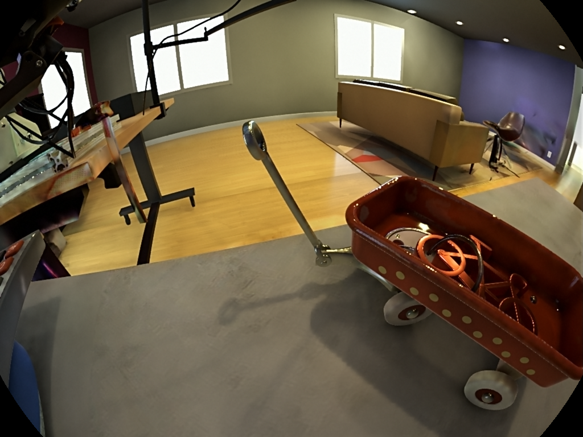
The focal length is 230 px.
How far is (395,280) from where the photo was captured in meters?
0.06

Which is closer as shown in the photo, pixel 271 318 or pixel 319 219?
pixel 271 318

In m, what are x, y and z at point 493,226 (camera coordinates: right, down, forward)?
(0.078, 0.003, 0.064)

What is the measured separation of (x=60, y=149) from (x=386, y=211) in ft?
1.32

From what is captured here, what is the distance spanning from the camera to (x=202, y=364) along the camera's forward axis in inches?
2.69

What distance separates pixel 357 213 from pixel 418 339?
57mm

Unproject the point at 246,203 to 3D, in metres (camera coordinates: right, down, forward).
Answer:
(-0.317, -0.106, 1.576)

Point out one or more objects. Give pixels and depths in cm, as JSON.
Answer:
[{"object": "red toy wagon", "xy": [405, 196], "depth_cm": 9.1}]

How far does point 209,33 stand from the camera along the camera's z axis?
702 millimetres

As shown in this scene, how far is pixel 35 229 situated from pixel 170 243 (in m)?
1.07

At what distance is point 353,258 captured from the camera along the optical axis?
0.281 feet

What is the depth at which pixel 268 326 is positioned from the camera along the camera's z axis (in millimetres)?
83

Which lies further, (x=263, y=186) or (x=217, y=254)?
(x=263, y=186)

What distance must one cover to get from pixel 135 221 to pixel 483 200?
1.89 metres

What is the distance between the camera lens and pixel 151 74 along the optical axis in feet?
2.23

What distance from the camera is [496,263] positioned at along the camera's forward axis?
6.4 cm

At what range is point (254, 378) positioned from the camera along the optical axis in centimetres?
6.5

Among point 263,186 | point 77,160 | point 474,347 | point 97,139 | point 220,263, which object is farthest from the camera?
point 263,186
